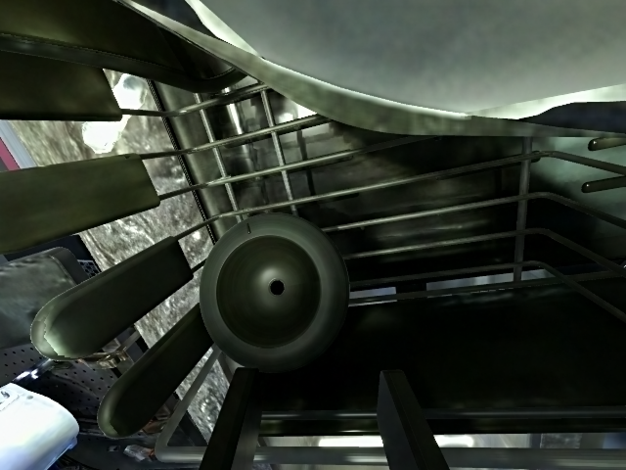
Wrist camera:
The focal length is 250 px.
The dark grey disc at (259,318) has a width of 3.4 inches.
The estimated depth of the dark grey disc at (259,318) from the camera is 5.8 inches.
